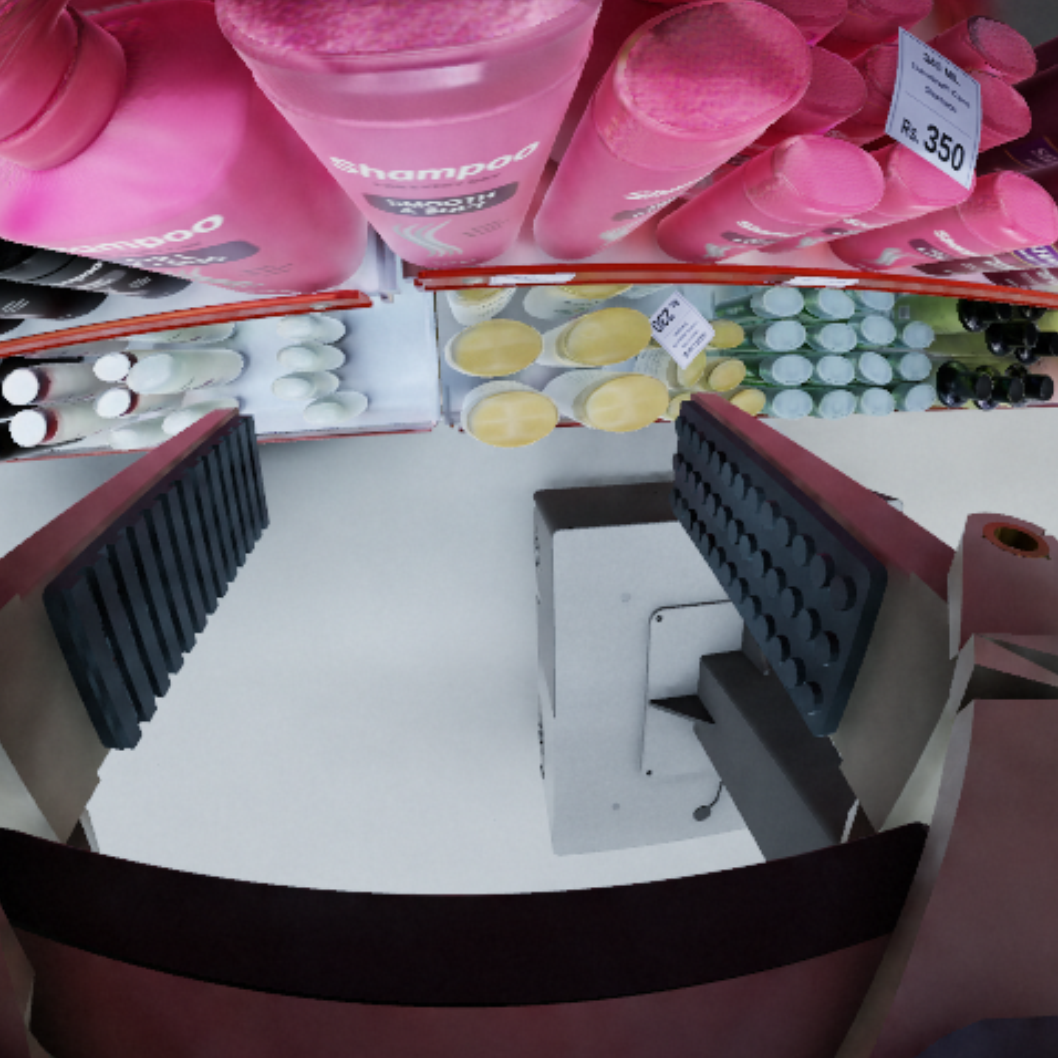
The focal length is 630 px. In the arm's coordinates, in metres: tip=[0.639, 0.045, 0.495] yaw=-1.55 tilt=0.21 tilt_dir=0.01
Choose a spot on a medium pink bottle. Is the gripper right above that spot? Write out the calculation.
Medium pink bottle: pixel (707, 78)
Spot straight below the gripper: (471, 382)
Gap right in the picture ≈ 0.054 m
Gap up in the picture ≈ 0.075 m
Picture right, in the arm's axes = (cos(yaw), sin(yaw)) = (cos(-1.55), sin(-1.55)) = (0.021, -1.000)
Picture up, in the arm's axes = (-sin(yaw), cos(yaw)) = (1.000, 0.021)
Move = gap right × picture right + gap up × picture up = 0.054 × (0.021, -1.000) + 0.075 × (1.000, 0.021) = (0.076, -0.052) m
New position = tip + move = (0.639, 0.045) + (0.076, -0.052) = (0.715, -0.007) m
Distance to move = √(0.076² + (-0.052)²) = 0.092 m
Lined up (within 0.02 m)? 0.092 ≥ 0.02, so no
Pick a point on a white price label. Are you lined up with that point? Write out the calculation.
White price label: pixel (924, 80)
Spot straight below the gripper: (471, 382)
Gap right in the picture ≈ 0.157 m
Gap up in the picture ≈ 0.113 m
Picture right, in the arm's axes = (cos(yaw), sin(yaw)) = (cos(-1.55), sin(-1.55)) = (0.021, -1.000)
Picture up, in the arm's axes = (-sin(yaw), cos(yaw)) = (1.000, 0.021)
Move = gap right × picture right + gap up × picture up = 0.157 × (0.021, -1.000) + 0.113 × (1.000, 0.021) = (0.116, -0.155) m
New position = tip + move = (0.639, 0.045) + (0.116, -0.155) = (0.755, -0.110) m
Distance to move = √(0.116² + (-0.155)²) = 0.194 m
Lined up (within 0.02 m)? 0.194 ≥ 0.02, so no
